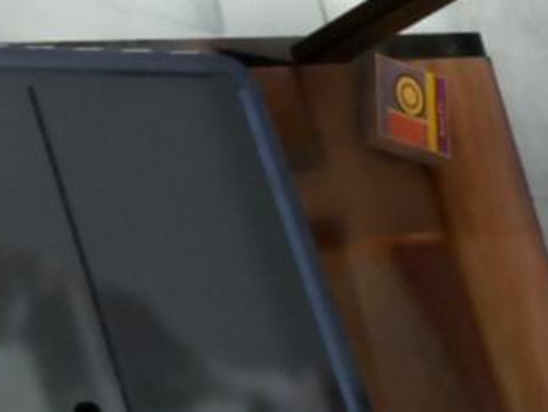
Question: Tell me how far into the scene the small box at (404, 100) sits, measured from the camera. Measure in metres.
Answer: 2.15

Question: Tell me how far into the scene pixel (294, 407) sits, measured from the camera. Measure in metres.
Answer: 1.60

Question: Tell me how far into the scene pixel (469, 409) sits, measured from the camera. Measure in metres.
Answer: 2.11

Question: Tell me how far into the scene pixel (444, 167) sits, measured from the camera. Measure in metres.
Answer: 2.19

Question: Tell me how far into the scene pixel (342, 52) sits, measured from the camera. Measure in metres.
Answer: 2.11

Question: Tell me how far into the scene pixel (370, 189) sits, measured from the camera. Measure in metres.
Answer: 2.12

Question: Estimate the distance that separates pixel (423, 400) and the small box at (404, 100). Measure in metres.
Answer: 0.27

